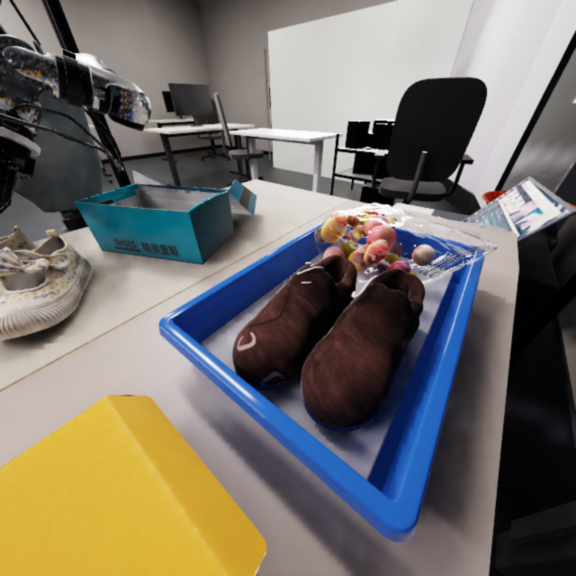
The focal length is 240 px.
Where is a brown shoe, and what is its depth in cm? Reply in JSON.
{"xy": [366, 334], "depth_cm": 19.6}
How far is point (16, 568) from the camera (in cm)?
10.0
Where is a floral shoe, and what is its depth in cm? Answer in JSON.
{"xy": [31, 307], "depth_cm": 28.6}
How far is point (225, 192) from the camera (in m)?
0.462
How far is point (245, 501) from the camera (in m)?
0.174
